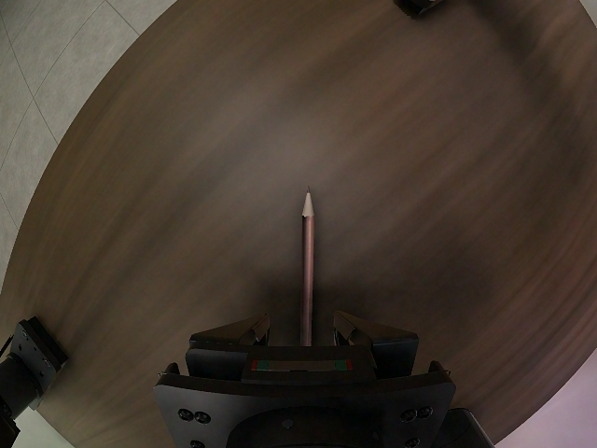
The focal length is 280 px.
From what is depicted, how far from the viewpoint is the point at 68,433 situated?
25.4cm

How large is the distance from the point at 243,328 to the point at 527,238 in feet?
0.734

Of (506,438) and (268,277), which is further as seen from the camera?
(506,438)

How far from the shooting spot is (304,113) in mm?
165

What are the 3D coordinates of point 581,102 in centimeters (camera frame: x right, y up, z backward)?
(27.1, 11.7, -14.9)

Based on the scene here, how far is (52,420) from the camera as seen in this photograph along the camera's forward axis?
0.251 meters

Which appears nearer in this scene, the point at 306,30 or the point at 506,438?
the point at 306,30

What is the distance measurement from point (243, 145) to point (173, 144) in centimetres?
5.0

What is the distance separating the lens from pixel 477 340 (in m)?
0.194

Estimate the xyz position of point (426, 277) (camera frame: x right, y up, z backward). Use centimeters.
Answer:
(9.2, -3.8, -18.3)

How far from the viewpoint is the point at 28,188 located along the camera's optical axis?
929 mm

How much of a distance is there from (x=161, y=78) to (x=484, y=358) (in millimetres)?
353

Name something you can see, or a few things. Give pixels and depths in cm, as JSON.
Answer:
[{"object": "pink pencil", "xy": [308, 285], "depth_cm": 17.8}]

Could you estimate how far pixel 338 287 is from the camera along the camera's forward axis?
18.6 cm

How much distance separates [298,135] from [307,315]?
11.7cm

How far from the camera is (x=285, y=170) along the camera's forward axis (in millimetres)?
172

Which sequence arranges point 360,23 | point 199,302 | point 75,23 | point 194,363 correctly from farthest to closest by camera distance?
1. point 75,23
2. point 199,302
3. point 360,23
4. point 194,363

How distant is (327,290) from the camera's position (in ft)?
0.612
